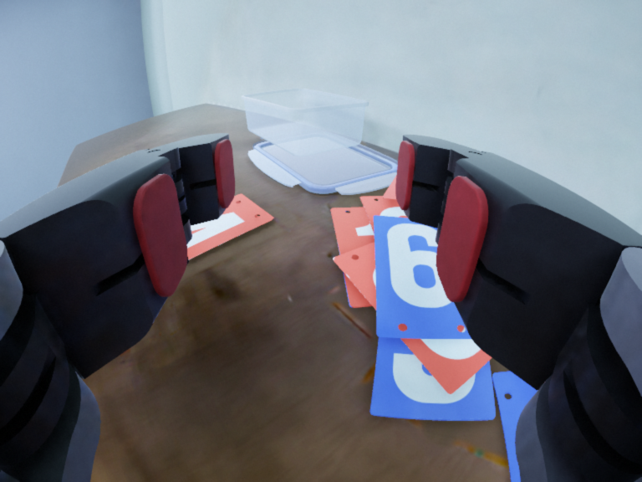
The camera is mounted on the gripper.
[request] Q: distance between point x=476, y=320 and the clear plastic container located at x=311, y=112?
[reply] Straight line: 37.5 centimetres.
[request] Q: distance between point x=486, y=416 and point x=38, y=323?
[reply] Straight line: 19.7 centimetres.
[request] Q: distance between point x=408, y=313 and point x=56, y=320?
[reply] Straight line: 19.0 centimetres.
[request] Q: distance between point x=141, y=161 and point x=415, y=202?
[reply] Straight line: 11.6 centimetres.
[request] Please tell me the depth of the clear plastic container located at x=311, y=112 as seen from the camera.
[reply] Close to 37.4 centimetres.
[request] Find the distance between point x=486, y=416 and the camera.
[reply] Estimated at 12.5 centimetres.
